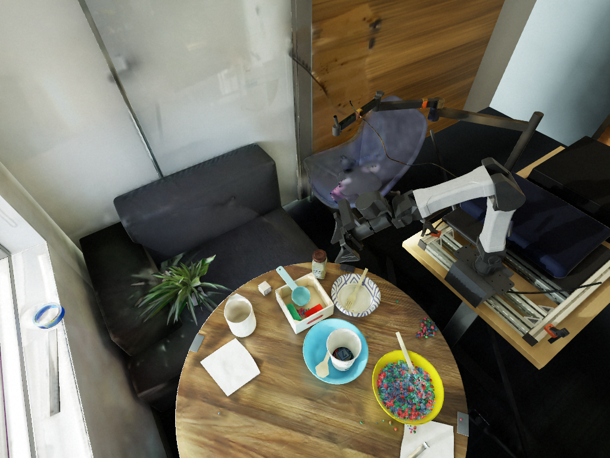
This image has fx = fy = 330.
(1) Is the cream cylindrical container @ (x=246, y=322) nearer the camera than the potted plant @ (x=190, y=285) is?
Solution: yes
(2) How far into the scene is the patterned paper bowl @ (x=348, y=283), counting from the camera? Measure in cm.
Solution: about 109 centimetres
(3) Guess how far the white napkin @ (x=235, y=359) is from the lens. Measure in cm.
Solution: about 95 centimetres
(4) Estimate depth: the spot at (x=607, y=457). Measure in cm.
Solution: about 164 centimetres
(5) Work out how far the spot at (x=239, y=291) is from the camera's viewpoint. Measure in cm.
Solution: about 109 centimetres
(6) hey which is further back, the spot at (x=406, y=114) or the spot at (x=90, y=407)
Solution: the spot at (x=406, y=114)
(7) The spot at (x=106, y=329) is it farther from camera than the spot at (x=590, y=203)?
Solution: yes
